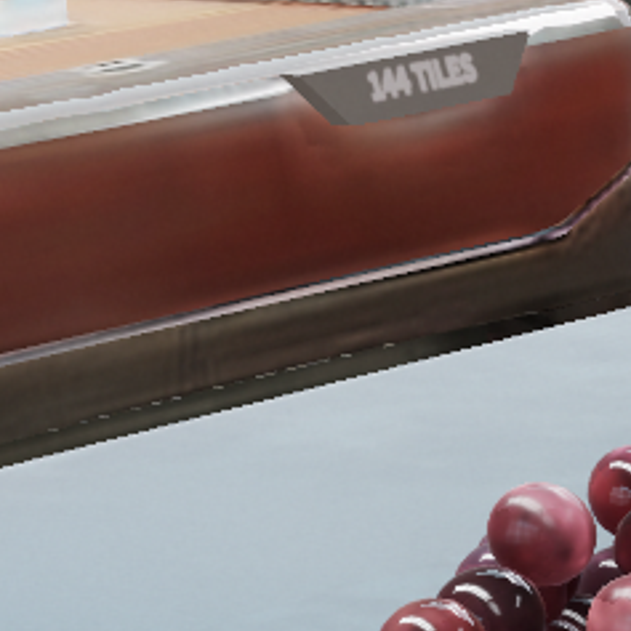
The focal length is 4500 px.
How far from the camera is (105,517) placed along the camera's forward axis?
41.01 inches

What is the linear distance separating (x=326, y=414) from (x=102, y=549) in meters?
0.142

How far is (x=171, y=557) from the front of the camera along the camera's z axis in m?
0.999

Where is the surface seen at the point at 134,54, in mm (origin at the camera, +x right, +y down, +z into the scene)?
(-77, -111, 1911)

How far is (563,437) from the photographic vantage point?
3.593ft

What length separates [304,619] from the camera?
3.079 ft

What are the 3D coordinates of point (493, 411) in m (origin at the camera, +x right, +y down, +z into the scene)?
(0.045, 0.024, 1.131)

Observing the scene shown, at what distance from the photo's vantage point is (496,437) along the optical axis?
1100 millimetres

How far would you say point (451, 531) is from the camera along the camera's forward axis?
1007 mm

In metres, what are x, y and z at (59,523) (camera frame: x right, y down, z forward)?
(-0.059, 0.048, 1.039)

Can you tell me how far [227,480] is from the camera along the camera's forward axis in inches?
42.21

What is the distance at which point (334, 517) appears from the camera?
102.7 cm

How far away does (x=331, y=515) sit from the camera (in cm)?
103.0
